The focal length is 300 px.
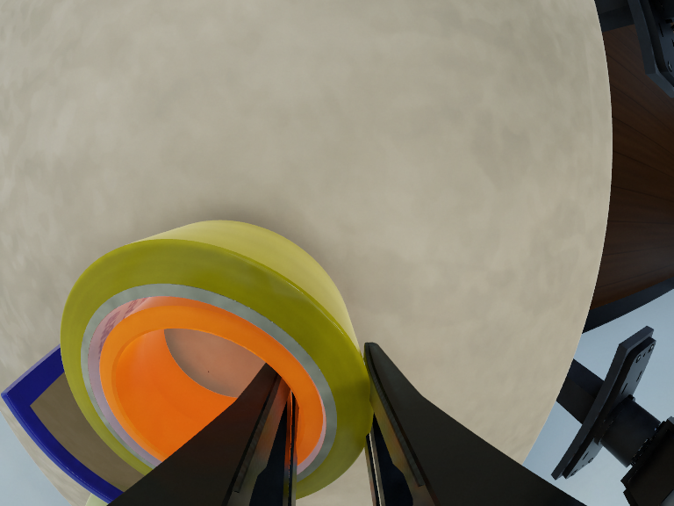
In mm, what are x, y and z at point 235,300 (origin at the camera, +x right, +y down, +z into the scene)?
(-23, 11, 65)

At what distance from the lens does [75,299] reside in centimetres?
6.1

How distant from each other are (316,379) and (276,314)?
2.0cm

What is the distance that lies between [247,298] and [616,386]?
0.350 m

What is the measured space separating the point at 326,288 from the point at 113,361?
68 millimetres

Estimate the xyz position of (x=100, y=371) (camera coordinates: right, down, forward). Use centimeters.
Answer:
(-7.1, 3.6, 6.6)

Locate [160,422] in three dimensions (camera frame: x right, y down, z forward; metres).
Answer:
(-0.065, 0.062, 0.085)

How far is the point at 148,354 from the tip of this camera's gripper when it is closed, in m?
0.070

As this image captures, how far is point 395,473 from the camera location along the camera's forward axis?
6.8 centimetres

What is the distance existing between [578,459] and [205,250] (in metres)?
0.428

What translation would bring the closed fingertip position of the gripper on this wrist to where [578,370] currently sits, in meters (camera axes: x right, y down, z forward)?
(0.315, 0.115, 0.182)

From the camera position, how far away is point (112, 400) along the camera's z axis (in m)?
0.068

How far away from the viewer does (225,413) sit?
0.054 meters

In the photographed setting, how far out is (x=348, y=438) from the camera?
7.7 centimetres

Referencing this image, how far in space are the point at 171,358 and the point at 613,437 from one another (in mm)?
401

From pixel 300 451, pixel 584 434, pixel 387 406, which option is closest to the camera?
pixel 387 406

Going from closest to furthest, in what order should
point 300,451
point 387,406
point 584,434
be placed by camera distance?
point 387,406 < point 300,451 < point 584,434

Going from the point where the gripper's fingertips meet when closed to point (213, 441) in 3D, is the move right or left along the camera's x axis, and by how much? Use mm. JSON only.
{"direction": "left", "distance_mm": 19}

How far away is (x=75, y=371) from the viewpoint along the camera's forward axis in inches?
2.55

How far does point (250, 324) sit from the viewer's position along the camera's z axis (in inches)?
2.73

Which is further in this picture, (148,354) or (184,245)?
(148,354)

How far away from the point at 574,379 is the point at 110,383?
1.395 ft

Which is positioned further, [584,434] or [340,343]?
[584,434]

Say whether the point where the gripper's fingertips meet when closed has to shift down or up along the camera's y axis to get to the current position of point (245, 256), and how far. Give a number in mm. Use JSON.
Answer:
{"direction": "up", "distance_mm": 35}

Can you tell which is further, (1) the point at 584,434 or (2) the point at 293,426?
(1) the point at 584,434

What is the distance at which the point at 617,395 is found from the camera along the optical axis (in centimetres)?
18.3

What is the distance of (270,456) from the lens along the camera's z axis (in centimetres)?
7.2
